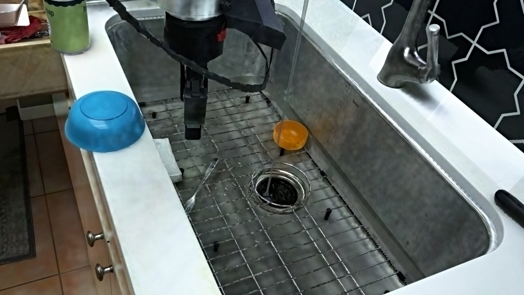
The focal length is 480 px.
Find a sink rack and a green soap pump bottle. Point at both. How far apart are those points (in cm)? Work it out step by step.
Sink rack: pixel (216, 244), depth ~ 84.9 cm
Green soap pump bottle: pixel (67, 39), depth ~ 83.2 cm
Difference in the image plane ~ 44.2 cm
Depth difference = 84.9 - 83.2 = 1.7 cm
Total distance = sqrt(difference in the image plane**2 + depth difference**2) = sqrt(44.2**2 + 1.7**2) = 44.2 cm
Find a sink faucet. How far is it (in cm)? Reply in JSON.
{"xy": [395, 75], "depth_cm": 85.6}
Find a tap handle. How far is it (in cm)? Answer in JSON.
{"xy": [424, 74], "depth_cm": 78.9}
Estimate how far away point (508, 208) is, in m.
0.664
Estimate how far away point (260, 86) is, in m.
0.575
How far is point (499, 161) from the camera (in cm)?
75.8
